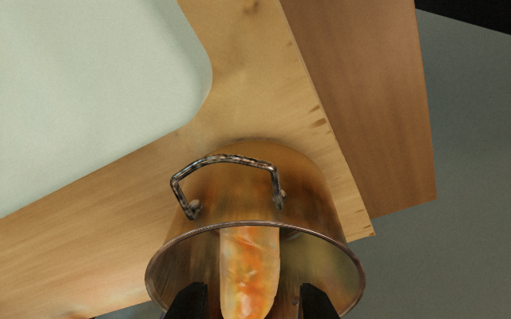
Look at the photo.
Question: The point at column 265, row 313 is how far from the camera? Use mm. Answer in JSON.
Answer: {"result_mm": 146}

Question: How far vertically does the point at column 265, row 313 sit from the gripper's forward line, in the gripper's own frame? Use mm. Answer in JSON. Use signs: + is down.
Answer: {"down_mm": 27}

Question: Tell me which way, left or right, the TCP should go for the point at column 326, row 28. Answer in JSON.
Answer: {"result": "right"}

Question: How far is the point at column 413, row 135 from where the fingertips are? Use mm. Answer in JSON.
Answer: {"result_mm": 129}

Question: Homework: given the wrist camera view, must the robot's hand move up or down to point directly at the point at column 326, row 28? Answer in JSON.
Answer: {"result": "up"}

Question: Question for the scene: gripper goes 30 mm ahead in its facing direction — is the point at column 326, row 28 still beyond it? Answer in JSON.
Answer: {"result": true}

